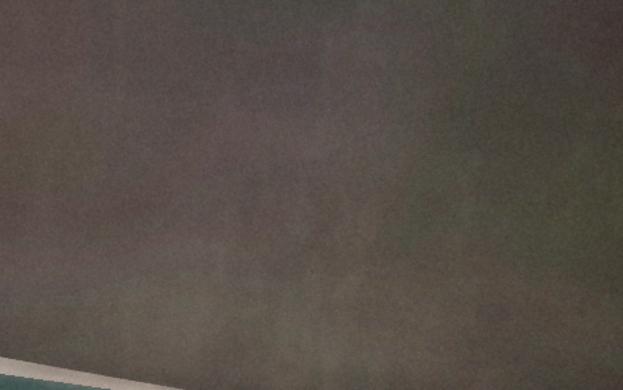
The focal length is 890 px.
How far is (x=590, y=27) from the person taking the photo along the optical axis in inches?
7.57

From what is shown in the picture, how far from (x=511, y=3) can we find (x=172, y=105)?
7.7 centimetres

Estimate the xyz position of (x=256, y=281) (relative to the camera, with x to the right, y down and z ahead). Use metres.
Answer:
(-0.013, 0.020, 0.208)

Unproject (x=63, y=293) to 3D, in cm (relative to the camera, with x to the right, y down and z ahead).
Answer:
(-5.9, 2.3, 21.0)

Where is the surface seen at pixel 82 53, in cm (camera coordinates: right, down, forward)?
(-5.0, -3.1, 19.5)

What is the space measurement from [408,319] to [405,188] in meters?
0.032

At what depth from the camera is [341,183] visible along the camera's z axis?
0.663ft

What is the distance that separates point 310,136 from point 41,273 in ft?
0.234

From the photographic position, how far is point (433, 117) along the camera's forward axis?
0.649 feet

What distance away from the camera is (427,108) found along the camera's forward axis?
19.7 cm

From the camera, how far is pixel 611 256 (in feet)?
0.674

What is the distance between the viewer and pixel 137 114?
0.199 m

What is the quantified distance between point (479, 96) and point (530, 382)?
7.2 centimetres

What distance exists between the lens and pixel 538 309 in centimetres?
20.9

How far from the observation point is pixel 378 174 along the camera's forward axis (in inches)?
7.92

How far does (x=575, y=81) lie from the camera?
0.195 metres

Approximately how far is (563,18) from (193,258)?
3.88 inches

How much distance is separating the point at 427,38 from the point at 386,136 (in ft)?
0.076
